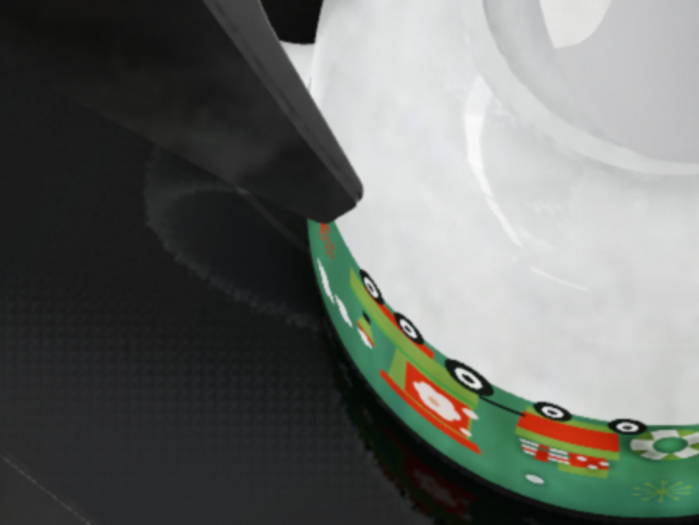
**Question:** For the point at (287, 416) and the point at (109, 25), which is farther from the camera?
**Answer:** The more distant is the point at (287, 416).

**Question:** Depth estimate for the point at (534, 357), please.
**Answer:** Roughly 23.5 inches.

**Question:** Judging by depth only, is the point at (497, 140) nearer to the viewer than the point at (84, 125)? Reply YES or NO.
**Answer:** YES.

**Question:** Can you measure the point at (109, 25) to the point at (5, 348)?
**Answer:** About 8.3 inches apart.

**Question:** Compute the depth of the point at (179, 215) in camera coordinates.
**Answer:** Maybe 26.5 inches.

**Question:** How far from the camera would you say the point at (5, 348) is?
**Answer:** Roughly 26.2 inches from the viewpoint.

